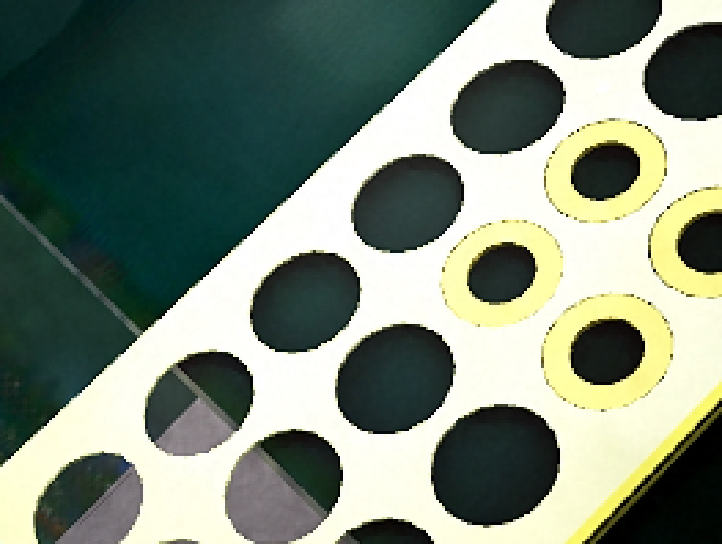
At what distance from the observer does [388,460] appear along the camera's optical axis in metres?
0.311

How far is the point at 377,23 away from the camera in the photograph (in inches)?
14.83

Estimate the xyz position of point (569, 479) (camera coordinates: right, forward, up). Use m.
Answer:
(0.036, 0.297, -0.036)

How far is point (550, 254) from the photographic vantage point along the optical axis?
32.3 centimetres

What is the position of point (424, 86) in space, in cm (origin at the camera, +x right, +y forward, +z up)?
(1.3, 35.7, 3.9)

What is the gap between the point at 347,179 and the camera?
0.351 metres

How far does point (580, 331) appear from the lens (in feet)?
1.025

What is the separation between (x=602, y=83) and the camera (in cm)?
34.1

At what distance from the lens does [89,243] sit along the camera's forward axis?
14.62 inches

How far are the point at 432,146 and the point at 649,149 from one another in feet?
0.148

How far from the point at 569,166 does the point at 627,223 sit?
0.019 m

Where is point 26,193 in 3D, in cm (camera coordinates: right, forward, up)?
(-7.6, 38.7, 1.8)

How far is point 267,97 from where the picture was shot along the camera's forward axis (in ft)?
1.234

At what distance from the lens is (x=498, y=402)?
310mm

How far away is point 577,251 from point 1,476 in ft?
0.398
